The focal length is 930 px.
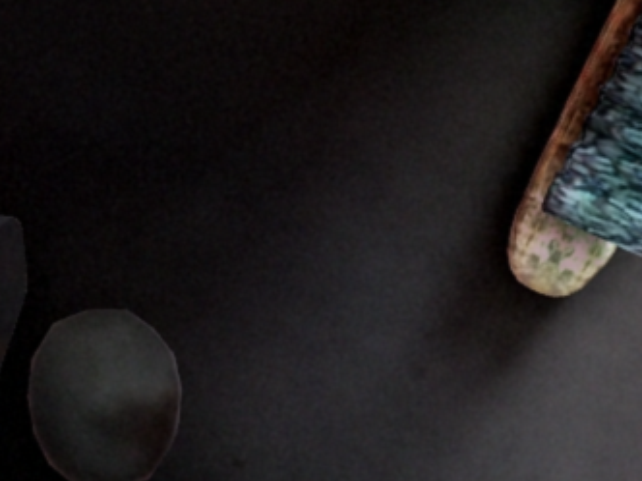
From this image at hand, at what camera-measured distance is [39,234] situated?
23.2cm

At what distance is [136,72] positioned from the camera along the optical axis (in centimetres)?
21.9

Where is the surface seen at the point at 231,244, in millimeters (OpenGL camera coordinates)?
(-22, -1, -228)

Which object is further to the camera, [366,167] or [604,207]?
[366,167]

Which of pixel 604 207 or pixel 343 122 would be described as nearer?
pixel 604 207

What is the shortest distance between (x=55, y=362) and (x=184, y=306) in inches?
1.42

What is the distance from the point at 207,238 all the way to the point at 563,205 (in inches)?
3.43

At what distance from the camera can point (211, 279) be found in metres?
0.231

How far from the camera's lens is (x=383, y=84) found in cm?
21.4

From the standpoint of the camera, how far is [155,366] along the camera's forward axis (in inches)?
8.55

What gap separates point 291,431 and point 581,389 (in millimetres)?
73

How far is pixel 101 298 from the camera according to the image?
9.26 inches

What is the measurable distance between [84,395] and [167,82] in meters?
0.075

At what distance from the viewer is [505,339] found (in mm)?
228

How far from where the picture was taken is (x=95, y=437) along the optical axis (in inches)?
8.07

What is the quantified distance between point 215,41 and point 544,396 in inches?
4.62

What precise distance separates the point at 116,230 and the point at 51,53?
0.046 meters

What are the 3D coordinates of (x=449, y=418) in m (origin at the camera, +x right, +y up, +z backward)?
(0.032, -0.044, -0.235)

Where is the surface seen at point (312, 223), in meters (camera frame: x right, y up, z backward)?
(-0.002, 0.004, -0.225)

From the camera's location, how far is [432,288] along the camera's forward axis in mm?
227
